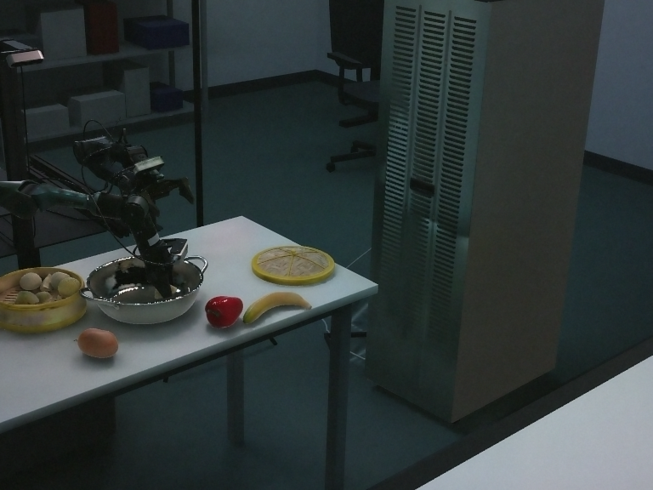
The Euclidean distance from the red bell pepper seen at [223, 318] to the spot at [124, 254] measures 52 cm.
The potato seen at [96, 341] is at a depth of 205 cm.
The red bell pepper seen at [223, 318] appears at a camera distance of 219 cm.
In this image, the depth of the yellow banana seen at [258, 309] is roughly 225 cm.
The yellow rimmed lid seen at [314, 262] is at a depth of 250 cm.
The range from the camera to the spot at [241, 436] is 307 cm.
